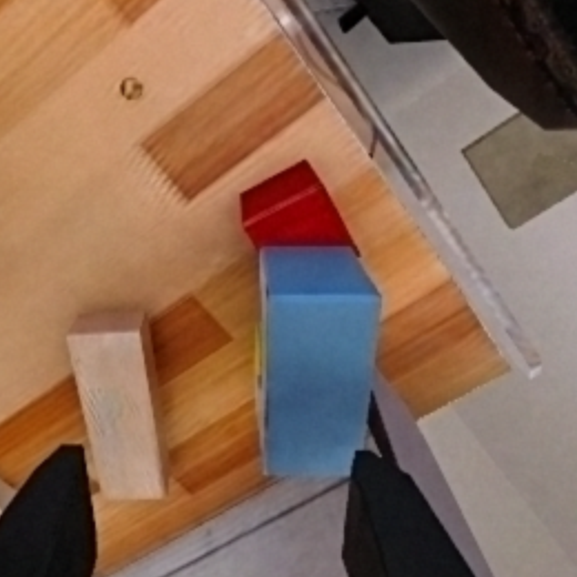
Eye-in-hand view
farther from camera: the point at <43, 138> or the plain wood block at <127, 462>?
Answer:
The plain wood block at <127, 462>.
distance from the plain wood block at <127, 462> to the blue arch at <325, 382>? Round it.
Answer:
Approximately 12 cm.
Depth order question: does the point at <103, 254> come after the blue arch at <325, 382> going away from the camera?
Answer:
Yes.
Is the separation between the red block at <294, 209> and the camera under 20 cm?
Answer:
Yes.
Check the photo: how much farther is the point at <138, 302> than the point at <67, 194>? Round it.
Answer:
Approximately 3 cm.
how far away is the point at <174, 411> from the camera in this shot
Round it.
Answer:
Approximately 21 cm.
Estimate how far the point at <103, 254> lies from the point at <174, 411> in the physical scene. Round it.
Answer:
Approximately 8 cm.
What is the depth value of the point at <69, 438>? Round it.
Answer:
Approximately 21 cm.
